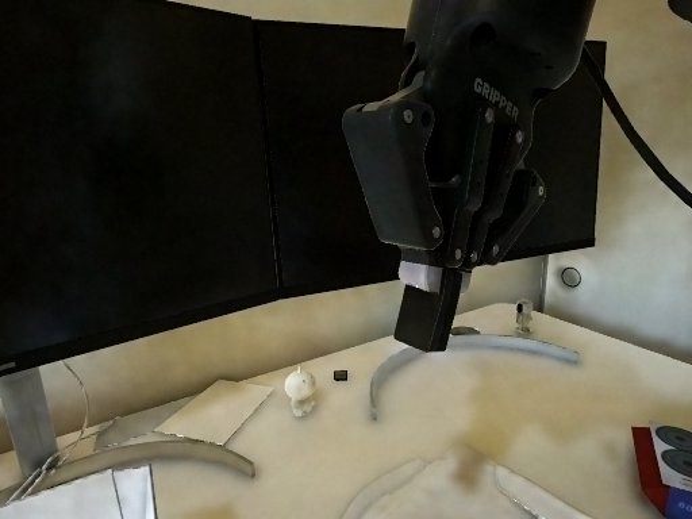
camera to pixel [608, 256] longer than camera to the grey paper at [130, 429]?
yes

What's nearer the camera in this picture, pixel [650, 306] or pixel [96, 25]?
pixel [96, 25]

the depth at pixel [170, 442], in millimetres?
about 551 mm

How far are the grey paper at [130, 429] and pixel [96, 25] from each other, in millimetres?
about 530 mm

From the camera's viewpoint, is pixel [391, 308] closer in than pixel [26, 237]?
no

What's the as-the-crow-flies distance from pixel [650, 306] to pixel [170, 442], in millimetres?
about 1024 mm

